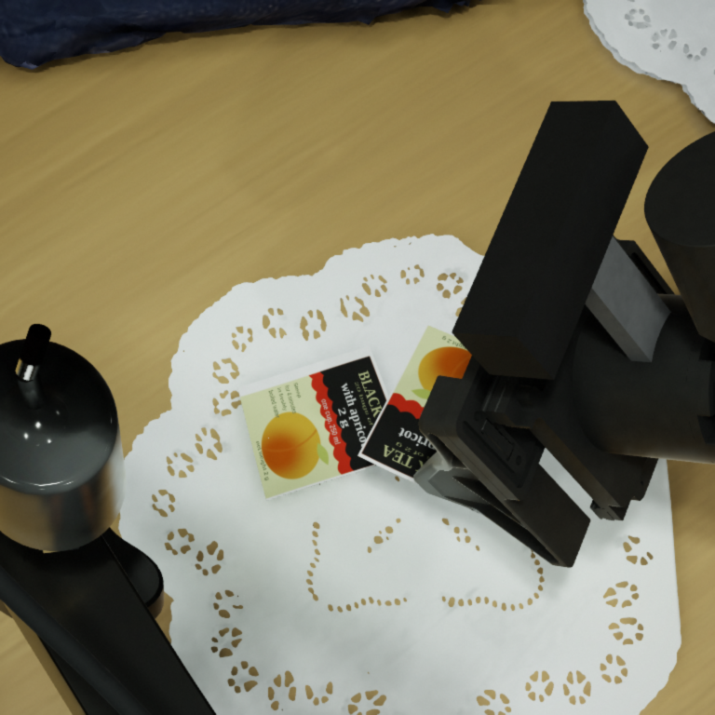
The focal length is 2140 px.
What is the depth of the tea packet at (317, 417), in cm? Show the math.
True size ≈ 5.2 cm
Opposite edges: (301, 366), (336, 478)
Size in pixels = √((336 - 301)² + (478 - 366)²) = 117 px
Depth = focal length · true size / size in pixels = 2140 · 5.2 / 117 = 95.1 cm
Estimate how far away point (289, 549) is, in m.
0.890
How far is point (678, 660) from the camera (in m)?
0.883
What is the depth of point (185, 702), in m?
0.407
